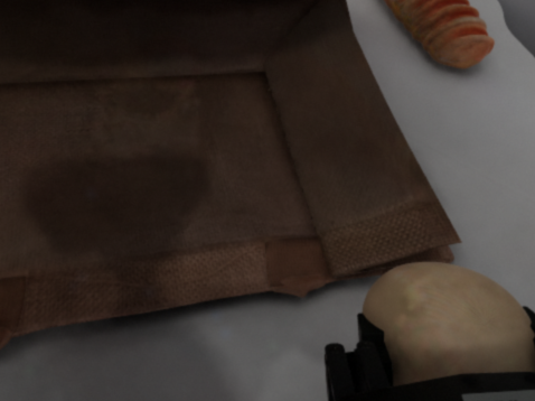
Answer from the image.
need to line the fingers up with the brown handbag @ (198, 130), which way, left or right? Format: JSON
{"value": "left"}

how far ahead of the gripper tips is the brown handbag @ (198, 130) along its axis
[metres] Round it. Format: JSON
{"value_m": 0.15}

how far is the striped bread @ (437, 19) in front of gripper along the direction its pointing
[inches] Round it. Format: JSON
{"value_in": 10}

